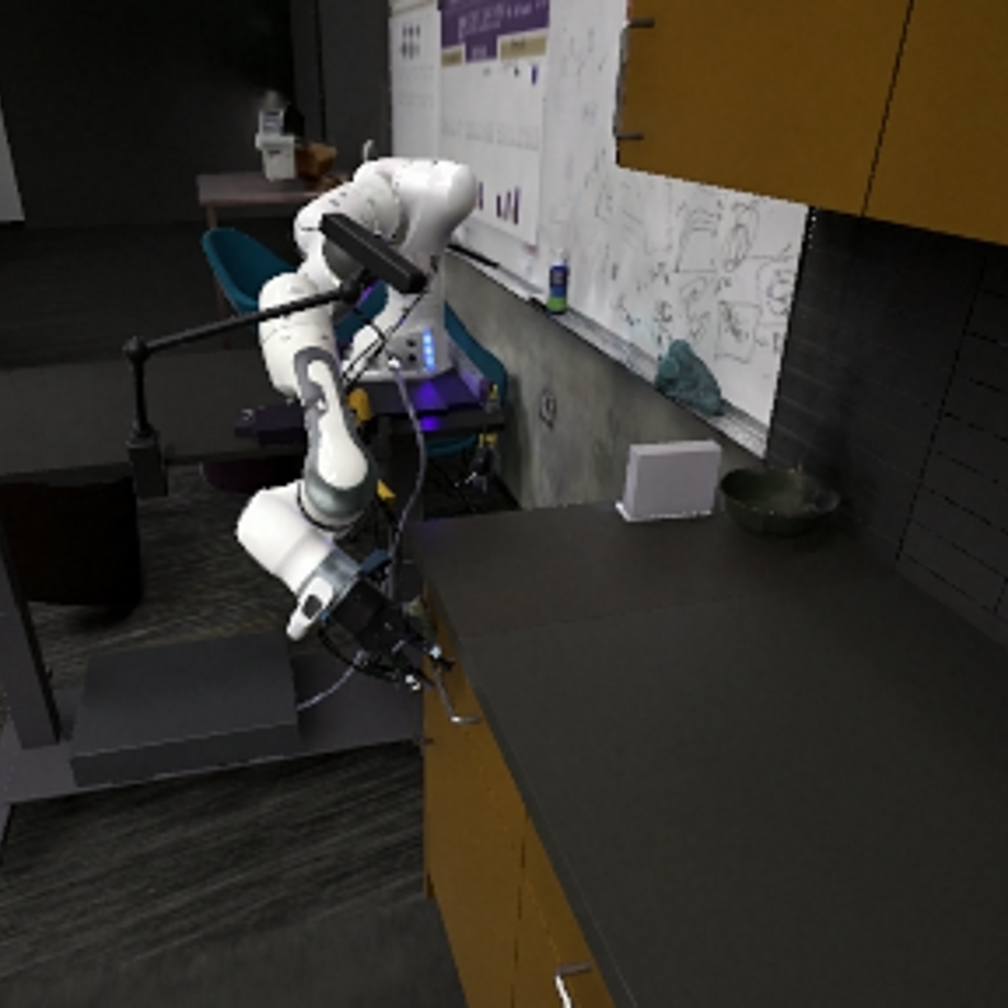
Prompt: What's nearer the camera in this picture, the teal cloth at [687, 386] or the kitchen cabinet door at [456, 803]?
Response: Going with the kitchen cabinet door.

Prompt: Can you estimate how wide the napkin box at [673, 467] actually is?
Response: Approximately 0.14 meters.

